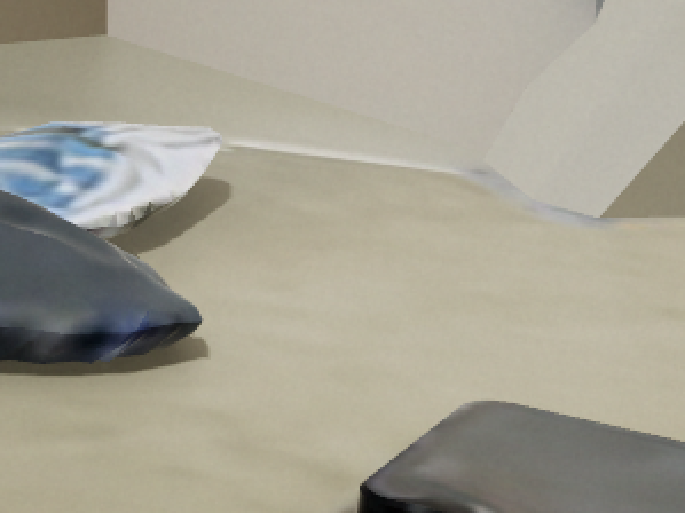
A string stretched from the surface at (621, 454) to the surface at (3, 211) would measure 18.3 centimeters.
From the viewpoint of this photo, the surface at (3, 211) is 75.7 centimeters away.
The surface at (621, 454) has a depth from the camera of 67.4 centimeters.
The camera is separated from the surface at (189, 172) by 87.8 centimeters.
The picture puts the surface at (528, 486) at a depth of 64.7 centimeters.
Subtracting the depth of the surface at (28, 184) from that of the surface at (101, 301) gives -11.4 centimeters.
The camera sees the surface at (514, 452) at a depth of 66.9 centimeters.
